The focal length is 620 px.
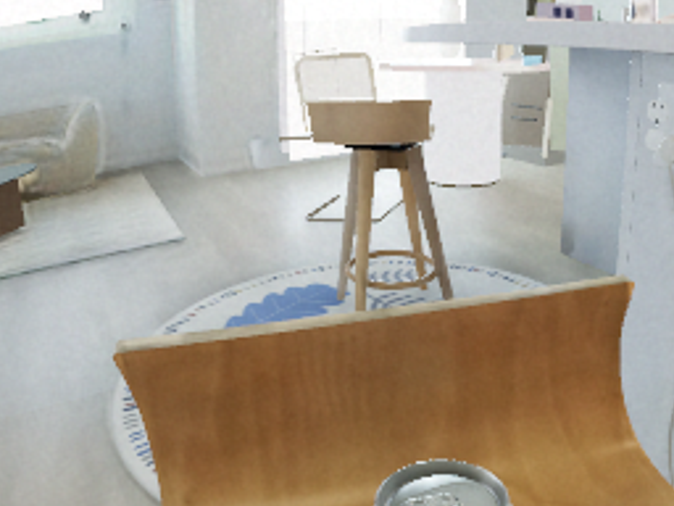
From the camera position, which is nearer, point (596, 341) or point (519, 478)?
point (519, 478)

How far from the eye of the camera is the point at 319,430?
0.40 m

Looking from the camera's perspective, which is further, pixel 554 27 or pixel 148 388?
pixel 554 27

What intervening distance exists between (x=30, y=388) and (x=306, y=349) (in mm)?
1668

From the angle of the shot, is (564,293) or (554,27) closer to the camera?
(564,293)

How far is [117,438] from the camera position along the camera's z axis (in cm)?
146.0

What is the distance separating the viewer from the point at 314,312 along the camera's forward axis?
6.838ft

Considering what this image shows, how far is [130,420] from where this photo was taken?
1.54 meters

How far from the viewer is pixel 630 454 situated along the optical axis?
0.39 metres

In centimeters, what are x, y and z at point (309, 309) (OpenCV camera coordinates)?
(-9.6, 19.1, 210.7)

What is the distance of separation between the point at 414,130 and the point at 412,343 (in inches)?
53.37

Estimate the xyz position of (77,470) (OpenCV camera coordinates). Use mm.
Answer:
(-648, 505, 1355)

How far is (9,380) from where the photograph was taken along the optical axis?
5.807 ft

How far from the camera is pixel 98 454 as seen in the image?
4.635 ft

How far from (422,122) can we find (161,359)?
4.596 feet

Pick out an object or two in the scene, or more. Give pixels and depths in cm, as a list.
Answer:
- stool (383,130): 169.2 cm

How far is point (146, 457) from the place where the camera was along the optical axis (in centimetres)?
138.6
